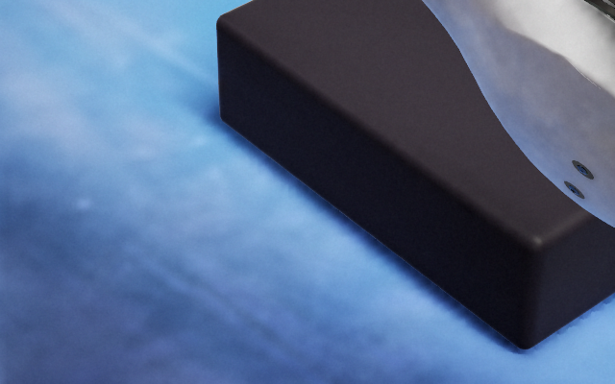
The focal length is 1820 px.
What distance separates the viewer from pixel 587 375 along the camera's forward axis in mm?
560

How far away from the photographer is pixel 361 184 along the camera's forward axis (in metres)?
0.594

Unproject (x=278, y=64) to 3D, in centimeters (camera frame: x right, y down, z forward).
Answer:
(-1.0, -4.2, 60.4)

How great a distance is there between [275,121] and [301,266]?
2.15 inches

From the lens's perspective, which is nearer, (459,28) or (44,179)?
(459,28)

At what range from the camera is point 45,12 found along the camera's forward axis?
705 millimetres

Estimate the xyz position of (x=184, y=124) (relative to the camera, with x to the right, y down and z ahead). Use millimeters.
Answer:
(-44, -24, 653)

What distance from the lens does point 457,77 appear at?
23.46 inches

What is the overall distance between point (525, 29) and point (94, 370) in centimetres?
26.2

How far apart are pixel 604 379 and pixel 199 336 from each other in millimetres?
127

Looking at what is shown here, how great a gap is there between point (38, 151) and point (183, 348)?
0.112 m

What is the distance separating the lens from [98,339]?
0.571 metres

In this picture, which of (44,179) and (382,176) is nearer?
(382,176)

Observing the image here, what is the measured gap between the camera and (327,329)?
22.62 inches

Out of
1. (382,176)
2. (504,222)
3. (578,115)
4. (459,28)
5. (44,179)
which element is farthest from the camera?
(44,179)

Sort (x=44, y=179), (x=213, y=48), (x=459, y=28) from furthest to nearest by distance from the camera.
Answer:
1. (x=213, y=48)
2. (x=44, y=179)
3. (x=459, y=28)

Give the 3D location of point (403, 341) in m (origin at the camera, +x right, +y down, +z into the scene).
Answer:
(0.030, 0.047, 0.571)

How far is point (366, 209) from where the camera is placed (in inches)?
23.55

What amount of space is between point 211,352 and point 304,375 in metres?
0.030

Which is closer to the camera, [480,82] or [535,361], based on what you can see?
[480,82]

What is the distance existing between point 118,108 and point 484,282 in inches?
6.62

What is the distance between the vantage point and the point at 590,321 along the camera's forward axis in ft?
1.896

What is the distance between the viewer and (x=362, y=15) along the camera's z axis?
622mm
